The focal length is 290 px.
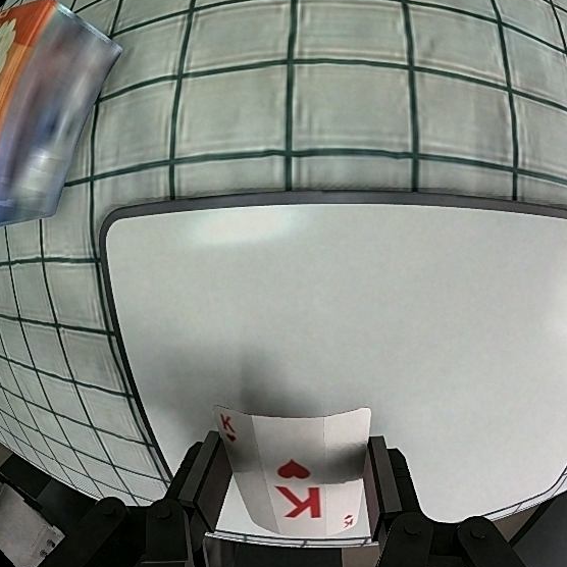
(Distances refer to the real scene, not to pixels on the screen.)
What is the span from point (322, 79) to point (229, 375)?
12.5 cm

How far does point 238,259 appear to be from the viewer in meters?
0.105

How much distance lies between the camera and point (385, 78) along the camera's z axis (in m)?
0.087

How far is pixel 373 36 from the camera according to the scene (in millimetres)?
82

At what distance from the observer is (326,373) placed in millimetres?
113

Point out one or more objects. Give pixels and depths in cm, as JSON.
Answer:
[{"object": "orange cookie box", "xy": [9, 178], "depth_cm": 7.9}, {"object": "playing card", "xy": [324, 465], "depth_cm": 9.0}]

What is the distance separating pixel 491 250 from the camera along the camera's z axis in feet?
0.299

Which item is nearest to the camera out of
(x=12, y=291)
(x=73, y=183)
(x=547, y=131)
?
(x=547, y=131)

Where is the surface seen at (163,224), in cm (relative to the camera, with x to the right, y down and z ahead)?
(-4.7, -2.2, 10.6)

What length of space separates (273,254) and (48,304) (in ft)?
0.471

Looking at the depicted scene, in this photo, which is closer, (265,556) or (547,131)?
(547,131)

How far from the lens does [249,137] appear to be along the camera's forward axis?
10.0 centimetres

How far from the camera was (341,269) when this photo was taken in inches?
3.99

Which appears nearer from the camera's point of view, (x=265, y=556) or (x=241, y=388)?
(x=241, y=388)

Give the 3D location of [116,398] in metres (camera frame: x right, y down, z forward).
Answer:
(-0.100, 0.066, 0.143)

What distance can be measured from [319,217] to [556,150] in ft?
0.385

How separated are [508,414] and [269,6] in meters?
0.227

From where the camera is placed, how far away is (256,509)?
0.107m
